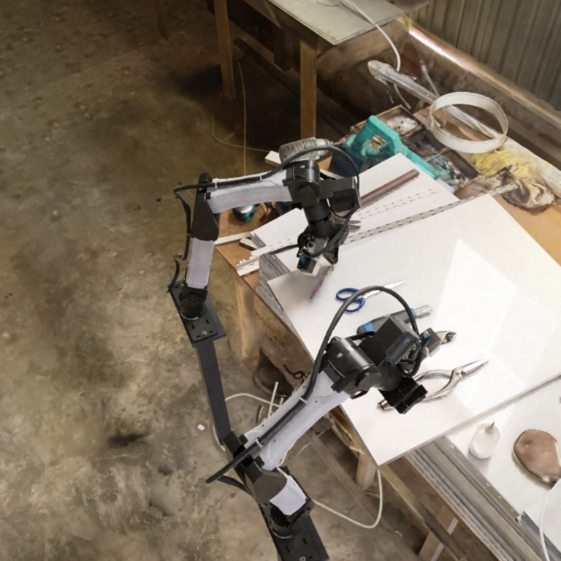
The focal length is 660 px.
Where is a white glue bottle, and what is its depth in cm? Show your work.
Pixel: (481, 444)
Opposite edges: (473, 435), (495, 446)
Span in the image = √((495 − 473)² + (446 − 435)²) = 25 px
Physical span ≈ 4.5 cm
Distance from the camera = focal length × physical span / span in the image = 660 × 4.5 / 25 = 118.8 cm
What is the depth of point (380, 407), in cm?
134.4
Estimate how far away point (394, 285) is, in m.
1.54
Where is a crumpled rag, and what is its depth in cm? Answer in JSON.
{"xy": [536, 187], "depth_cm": 199.9}
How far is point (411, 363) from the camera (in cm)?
115.6
